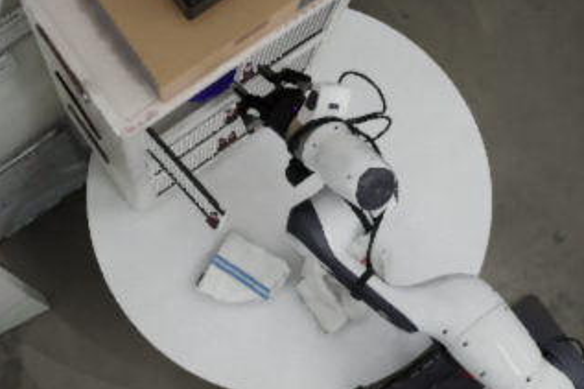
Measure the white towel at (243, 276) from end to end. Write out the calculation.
Real size ≈ 15.4 cm
Endpoints: (213, 258), (273, 294)
Size in the image = √((273 - 213)² + (294 - 258)²) = 70 px
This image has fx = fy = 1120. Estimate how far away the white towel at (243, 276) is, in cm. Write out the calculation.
Distance from the camera = focal length × real size / size in the image = 1120 × 15.4 / 70 = 246.4 cm
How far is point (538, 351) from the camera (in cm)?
159.9
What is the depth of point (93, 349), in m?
3.180
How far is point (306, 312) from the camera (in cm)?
246.4
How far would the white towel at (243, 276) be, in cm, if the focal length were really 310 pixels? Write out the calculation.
Distance from the camera = focal length × real size / size in the image = 310 × 15.4 / 70 = 68.2 cm
